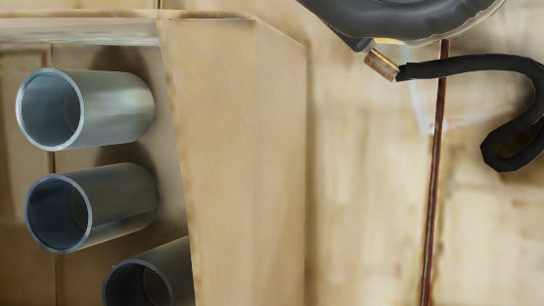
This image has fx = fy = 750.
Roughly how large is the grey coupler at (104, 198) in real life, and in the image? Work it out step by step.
Physical span: about 5.3 cm
Edges: (26, 224), (155, 182)
Span in the image = sqrt((155 - 26)^2 + (224 - 182)^2) = 136 px
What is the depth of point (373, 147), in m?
0.272
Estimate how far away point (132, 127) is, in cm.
28.3
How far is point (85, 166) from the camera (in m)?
0.311
